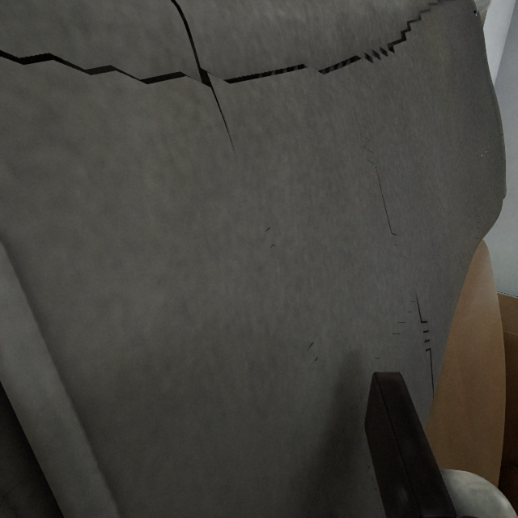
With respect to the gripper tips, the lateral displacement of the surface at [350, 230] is 1.2 in right.
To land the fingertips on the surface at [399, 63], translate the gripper 2.5 in right, 2.7 in up and 4.6 in forward.
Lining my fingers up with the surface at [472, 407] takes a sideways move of 8.5 in right.
